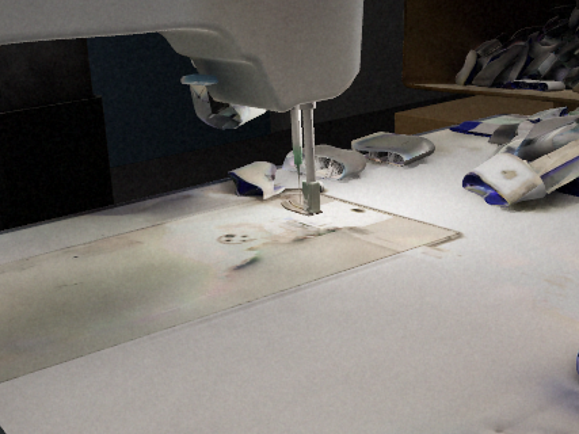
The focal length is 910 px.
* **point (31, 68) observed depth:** 44.2 inches
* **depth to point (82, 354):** 19.6 inches
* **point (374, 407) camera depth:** 16.8 inches
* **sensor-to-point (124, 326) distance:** 21.0 inches
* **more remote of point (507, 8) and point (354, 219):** point (507, 8)
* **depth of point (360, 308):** 21.4 inches
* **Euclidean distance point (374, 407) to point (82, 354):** 6.7 inches
